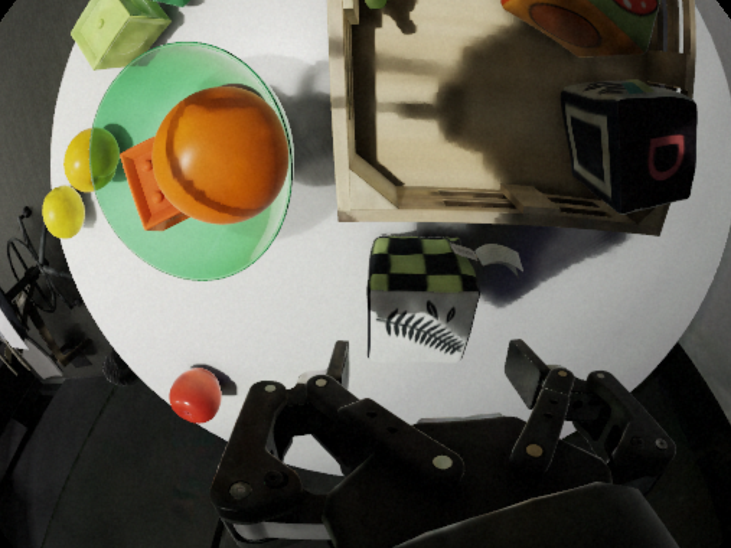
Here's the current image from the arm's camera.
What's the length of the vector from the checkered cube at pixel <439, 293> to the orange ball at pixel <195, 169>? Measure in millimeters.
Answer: 156 millimetres or so.
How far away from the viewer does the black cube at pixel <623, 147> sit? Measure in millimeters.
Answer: About 127 millimetres from the camera.
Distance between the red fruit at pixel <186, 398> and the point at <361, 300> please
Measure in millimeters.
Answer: Somewhere around 266 millimetres.
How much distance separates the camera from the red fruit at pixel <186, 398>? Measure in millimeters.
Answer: About 329 millimetres.
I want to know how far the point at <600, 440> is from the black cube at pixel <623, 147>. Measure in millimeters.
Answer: Approximately 160 millimetres.
